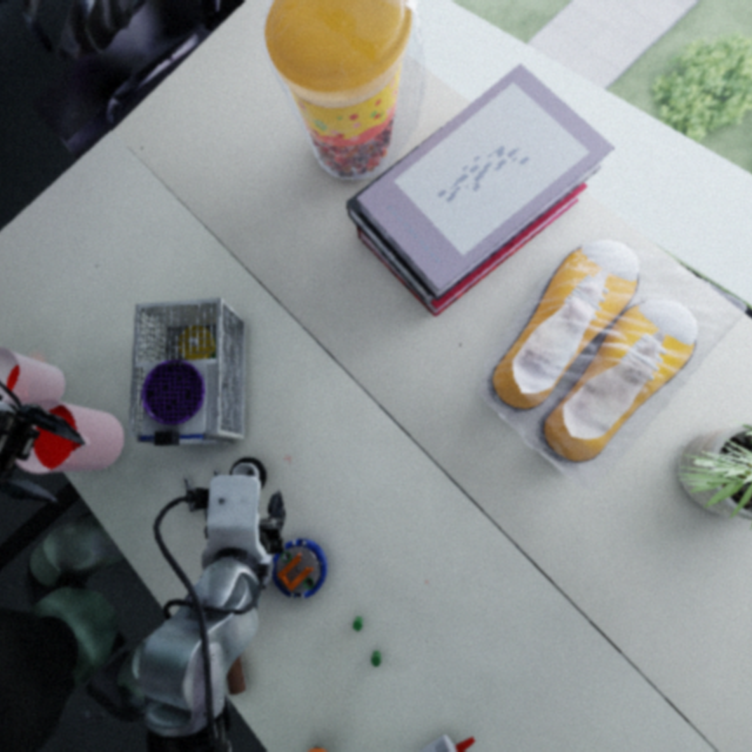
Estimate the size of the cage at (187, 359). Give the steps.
Actual size ≈ 18.1 cm
Opposite edges: (187, 299), (187, 443)
Size in the image = 443 − 299 = 144 px
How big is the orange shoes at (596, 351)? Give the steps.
Actual size ≈ 26.3 cm
Opposite edges: (522, 440), (671, 263)
Size in the image = √((671 − 522)² + (440 − 263)²) = 231 px
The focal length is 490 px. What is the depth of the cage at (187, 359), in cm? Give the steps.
Depth = focal length × actual size / size in the image = 490 × 18.1 / 144 = 61.6 cm
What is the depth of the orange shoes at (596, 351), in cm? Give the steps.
Depth = focal length × actual size / size in the image = 490 × 26.3 / 231 = 55.8 cm
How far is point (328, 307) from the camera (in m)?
0.695
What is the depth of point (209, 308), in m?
0.639
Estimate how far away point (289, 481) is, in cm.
65.8
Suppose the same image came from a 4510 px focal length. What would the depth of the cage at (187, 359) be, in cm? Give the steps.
Depth = focal length × actual size / size in the image = 4510 × 18.1 / 144 = 566.9 cm
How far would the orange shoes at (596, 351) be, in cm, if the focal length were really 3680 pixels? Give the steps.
Depth = focal length × actual size / size in the image = 3680 × 26.3 / 231 = 419.0 cm
